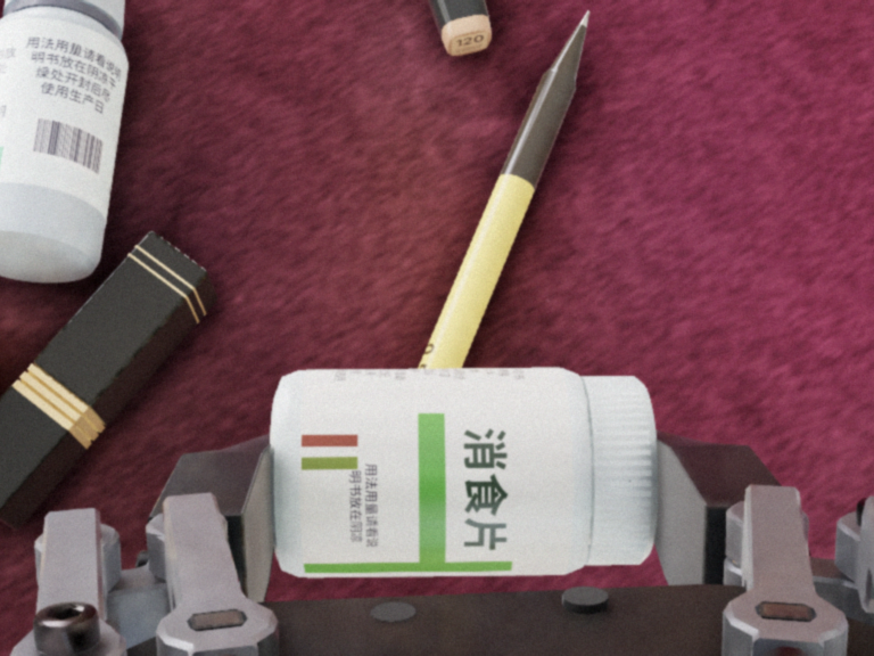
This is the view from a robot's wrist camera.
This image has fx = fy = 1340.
- How far in front of the end effector tip, along its axis, is the white bottle at (67, 123)?
- About 3.2 inches.
- How far must the arm move sideways so the gripper is aligned with the white bottle at (67, 123)?
- 3.3 inches to the left.
- I need the distance between the fingertips and the yellow pen at (459, 322).
- About 3.0 inches.
- pointing at the black lipstick case at (24, 468): required horizontal and vertical move
- 3.6 inches to the left, 0.8 inches down.
- How far does the hand need to go straight ahead to be even with the black lipstick case at (24, 468)?
- About 2.0 inches.
- how far is the white bottle at (67, 123) off the gripper line vertically in the hand cam
- 2.0 inches up.
